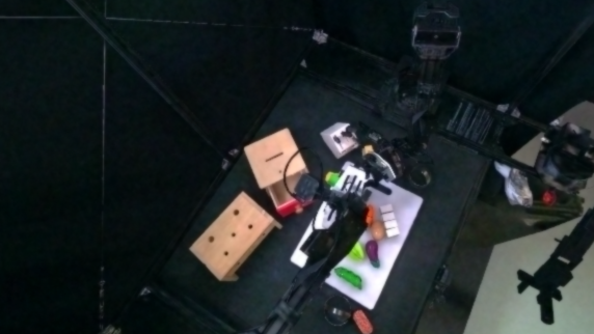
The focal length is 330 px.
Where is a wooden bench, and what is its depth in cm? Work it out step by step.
Location: (213, 237)
Opposite edges: (215, 220), (251, 253)
Apparent size = √((251 - 215)² + (253 - 220)²) = 49 px
Real size ≈ 13.7 cm
Depth = focal length × real size / apparent size = 330 × 13.7 / 49 = 92.3 cm
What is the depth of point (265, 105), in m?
1.19
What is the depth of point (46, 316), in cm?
70.9
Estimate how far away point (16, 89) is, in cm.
47.8
